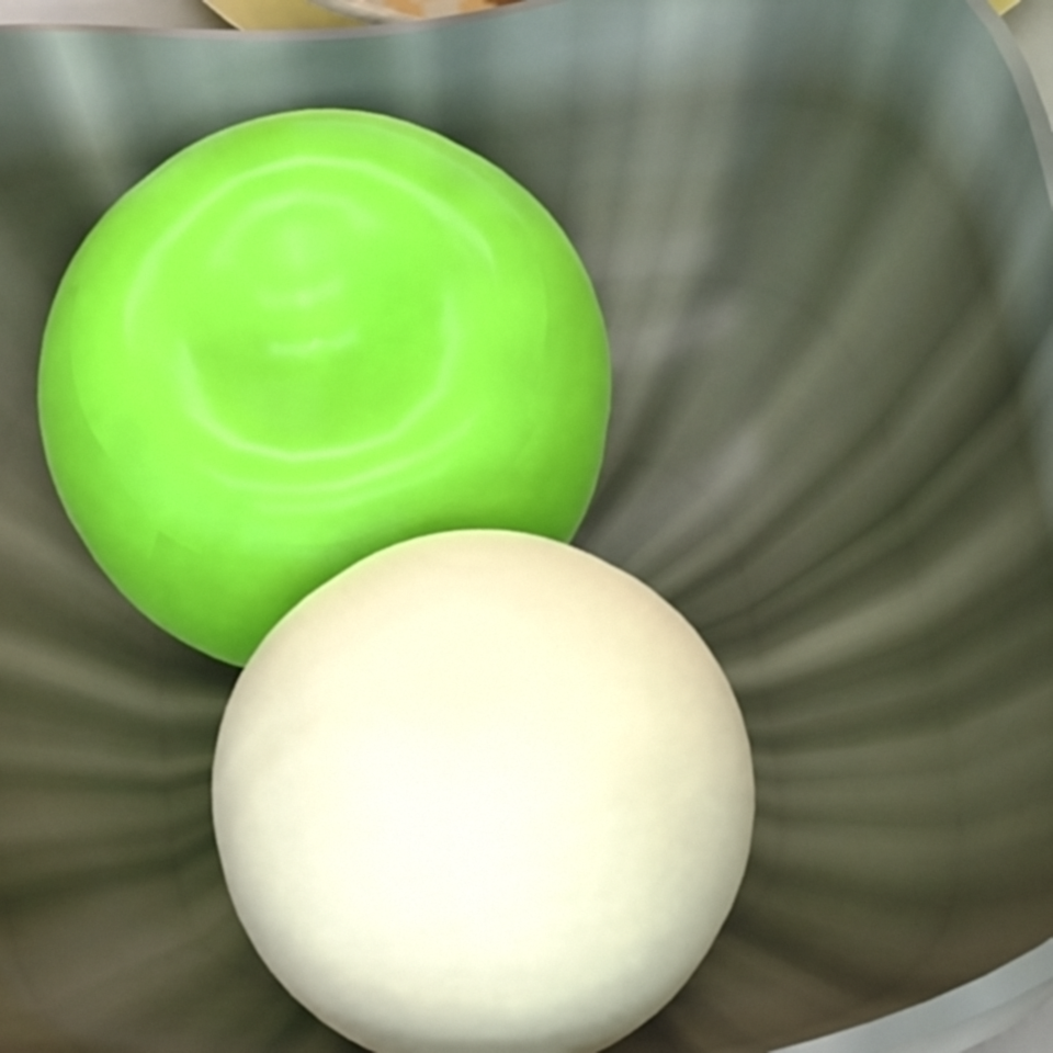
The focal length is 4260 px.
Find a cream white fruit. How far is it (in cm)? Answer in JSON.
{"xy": [409, 841], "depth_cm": 50.6}
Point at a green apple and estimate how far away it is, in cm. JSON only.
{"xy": [240, 368], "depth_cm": 56.1}
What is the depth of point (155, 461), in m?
0.56
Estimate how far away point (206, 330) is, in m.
0.56
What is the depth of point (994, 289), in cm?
58.8
